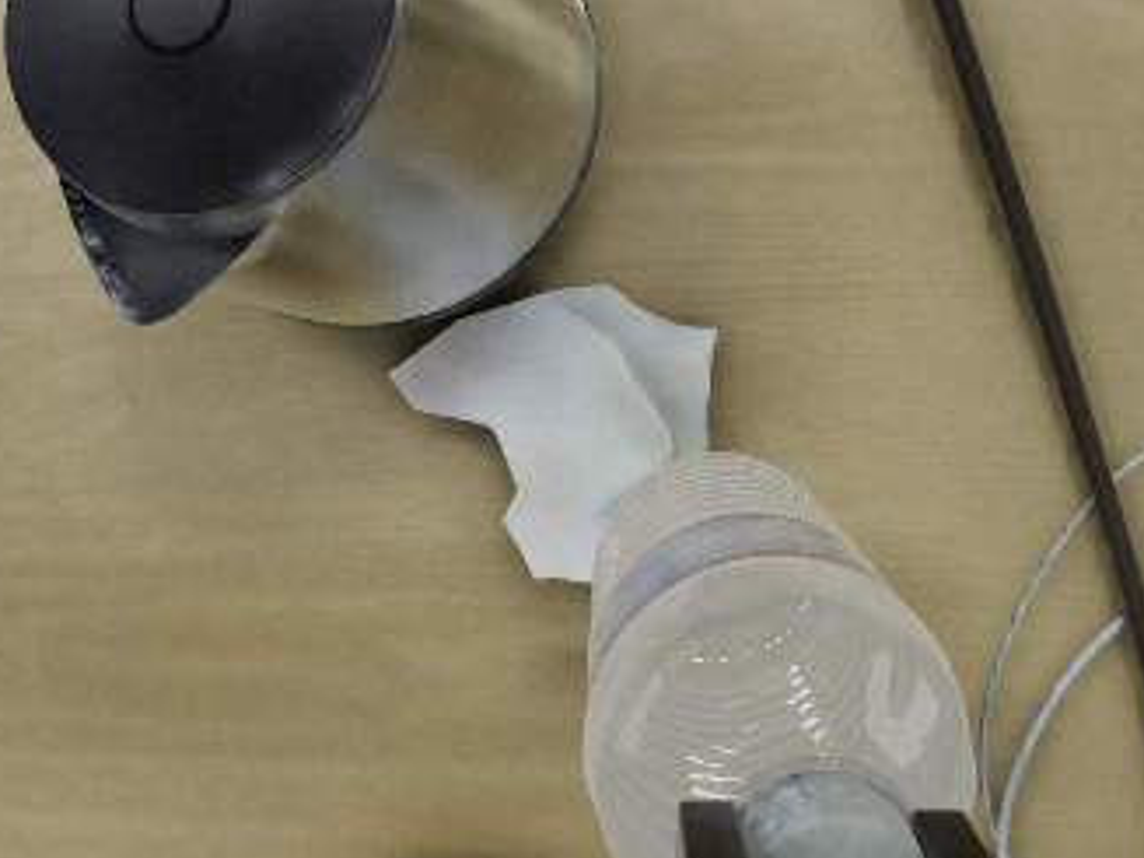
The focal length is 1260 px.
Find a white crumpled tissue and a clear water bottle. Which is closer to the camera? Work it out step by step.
White crumpled tissue: at (578, 418), depth ≈ 38.5 cm
Clear water bottle: at (746, 646), depth ≈ 18.3 cm
Depths: 18.3 < 38.5
Closer to the camera: clear water bottle
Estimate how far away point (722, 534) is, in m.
0.23
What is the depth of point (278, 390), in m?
0.40
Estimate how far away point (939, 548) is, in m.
0.42
